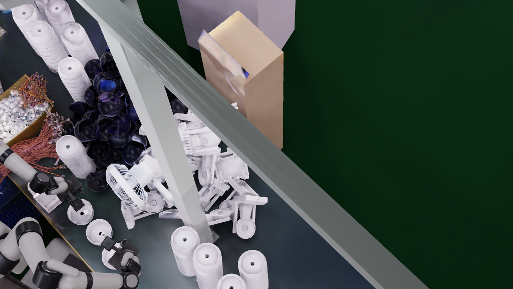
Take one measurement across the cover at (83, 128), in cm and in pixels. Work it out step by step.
Actual size ≈ 9.0 cm
Edges: (81, 120), (87, 141)
Apparent size = √((87 - 81)² + (141 - 120)²) = 22 px
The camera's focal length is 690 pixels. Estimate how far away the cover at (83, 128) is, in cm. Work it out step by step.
Depth = focal length · actual size / apparent size = 690 · 9.0 / 22 = 282.3 cm
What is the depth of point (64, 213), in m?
3.039
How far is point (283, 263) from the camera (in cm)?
292.1
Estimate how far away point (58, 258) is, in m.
3.577
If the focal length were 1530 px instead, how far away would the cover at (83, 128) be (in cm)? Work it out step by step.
Depth = focal length · actual size / apparent size = 1530 · 9.0 / 22 = 625.9 cm
